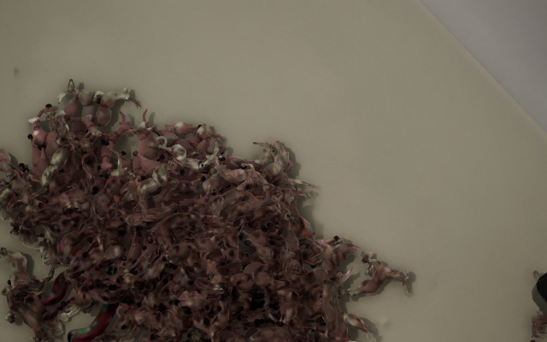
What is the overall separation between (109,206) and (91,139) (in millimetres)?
62

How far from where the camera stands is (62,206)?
1.70 metres

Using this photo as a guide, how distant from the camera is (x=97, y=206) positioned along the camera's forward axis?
1.69m

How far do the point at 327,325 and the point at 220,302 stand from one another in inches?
3.59

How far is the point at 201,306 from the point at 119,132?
185 mm

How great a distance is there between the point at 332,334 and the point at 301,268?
0.06 metres

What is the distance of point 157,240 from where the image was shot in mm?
1688

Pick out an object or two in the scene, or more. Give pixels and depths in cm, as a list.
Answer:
- curved lumpy figurine [186, 165]: 169.5 cm

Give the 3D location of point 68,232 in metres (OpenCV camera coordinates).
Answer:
(-0.171, 0.051, 1.697)

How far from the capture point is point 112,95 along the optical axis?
1752 mm

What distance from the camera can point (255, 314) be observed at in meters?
1.67

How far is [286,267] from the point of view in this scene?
1.66m

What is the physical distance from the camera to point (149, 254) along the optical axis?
1660mm

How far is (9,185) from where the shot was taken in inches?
67.51

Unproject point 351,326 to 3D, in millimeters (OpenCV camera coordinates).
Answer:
(64, 127, 1662)
